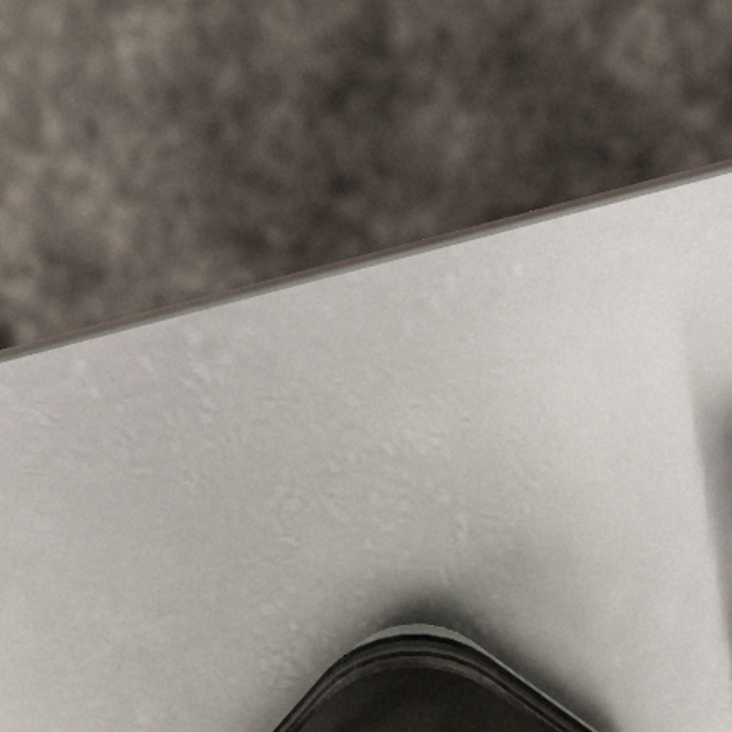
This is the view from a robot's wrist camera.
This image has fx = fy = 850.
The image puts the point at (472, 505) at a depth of 216 millimetres.
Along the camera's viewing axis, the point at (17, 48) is 934 millimetres out.
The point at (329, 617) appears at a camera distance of 226 millimetres.
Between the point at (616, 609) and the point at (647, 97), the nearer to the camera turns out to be the point at (616, 609).
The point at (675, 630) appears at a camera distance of 221 millimetres.
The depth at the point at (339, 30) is 907 millimetres.
